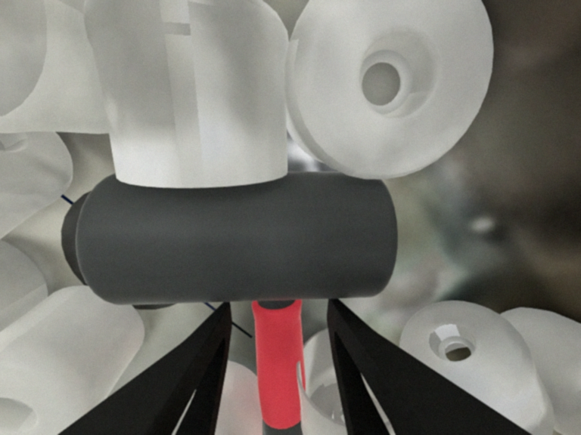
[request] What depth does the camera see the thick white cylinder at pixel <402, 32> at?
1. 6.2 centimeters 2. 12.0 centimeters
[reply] 1.
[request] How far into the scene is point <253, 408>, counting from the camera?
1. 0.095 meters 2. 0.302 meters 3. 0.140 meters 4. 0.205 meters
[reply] 3.
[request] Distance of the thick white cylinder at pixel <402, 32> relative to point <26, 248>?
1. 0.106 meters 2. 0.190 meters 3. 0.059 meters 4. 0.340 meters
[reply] 2.
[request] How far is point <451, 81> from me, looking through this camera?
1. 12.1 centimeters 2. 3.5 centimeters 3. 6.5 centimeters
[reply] 3.
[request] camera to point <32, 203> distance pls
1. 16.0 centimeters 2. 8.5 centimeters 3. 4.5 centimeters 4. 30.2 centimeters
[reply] 2.
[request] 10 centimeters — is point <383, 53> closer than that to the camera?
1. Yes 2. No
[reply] 1.
